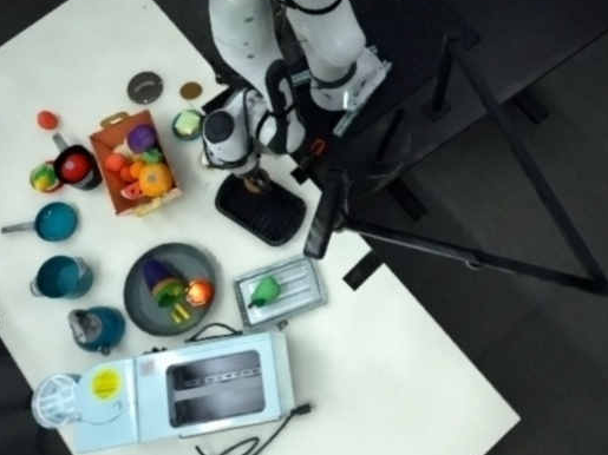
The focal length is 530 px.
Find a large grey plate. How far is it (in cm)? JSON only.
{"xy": [151, 320], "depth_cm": 140.5}
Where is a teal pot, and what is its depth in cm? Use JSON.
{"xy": [60, 282], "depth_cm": 145.0}
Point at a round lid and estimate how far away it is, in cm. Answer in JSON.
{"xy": [143, 90], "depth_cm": 159.5}
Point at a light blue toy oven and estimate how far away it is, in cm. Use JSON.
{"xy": [188, 393], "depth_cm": 117.9}
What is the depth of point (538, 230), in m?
2.199
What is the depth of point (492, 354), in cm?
207.0
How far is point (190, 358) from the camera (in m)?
1.179
